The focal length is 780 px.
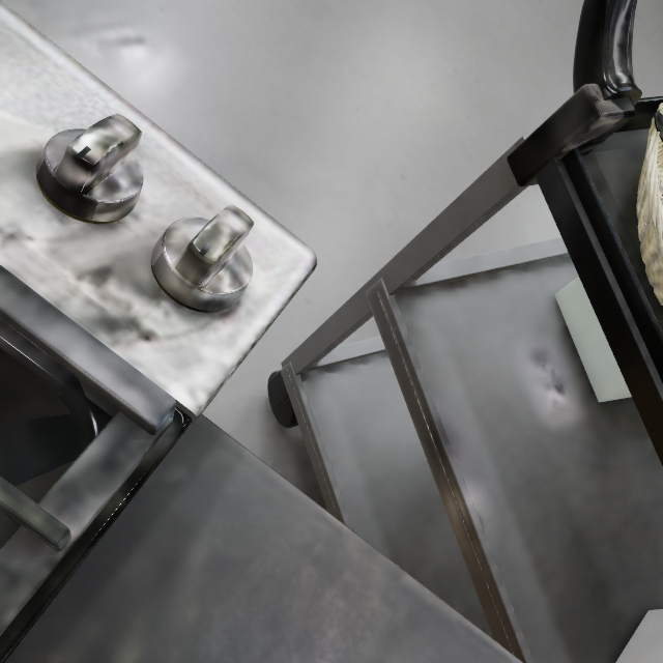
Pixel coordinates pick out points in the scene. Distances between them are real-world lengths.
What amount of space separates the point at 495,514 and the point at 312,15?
49.43 inches

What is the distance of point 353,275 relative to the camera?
1536 mm

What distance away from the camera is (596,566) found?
3.065 feet

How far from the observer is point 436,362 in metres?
0.947

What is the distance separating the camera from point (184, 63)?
156.1 centimetres

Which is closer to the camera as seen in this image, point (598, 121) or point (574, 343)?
point (598, 121)

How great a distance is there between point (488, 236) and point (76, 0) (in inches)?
37.92

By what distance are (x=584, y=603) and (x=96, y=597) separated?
27.26 inches

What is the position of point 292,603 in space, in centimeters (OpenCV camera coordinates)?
(-2.1, 14.6, 42.0)

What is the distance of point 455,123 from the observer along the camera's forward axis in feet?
5.840

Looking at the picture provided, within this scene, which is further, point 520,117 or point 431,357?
point 520,117

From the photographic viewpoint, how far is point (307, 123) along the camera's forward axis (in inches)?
63.89

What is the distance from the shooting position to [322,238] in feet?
5.048

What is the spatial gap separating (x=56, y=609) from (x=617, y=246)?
486 mm

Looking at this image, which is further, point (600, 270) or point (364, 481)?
point (364, 481)

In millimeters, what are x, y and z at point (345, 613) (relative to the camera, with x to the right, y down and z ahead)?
(8, 155, 428)

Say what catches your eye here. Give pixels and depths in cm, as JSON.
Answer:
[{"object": "stove knob", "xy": [83, 165], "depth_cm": 34.9}]

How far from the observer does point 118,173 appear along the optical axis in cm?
37.4
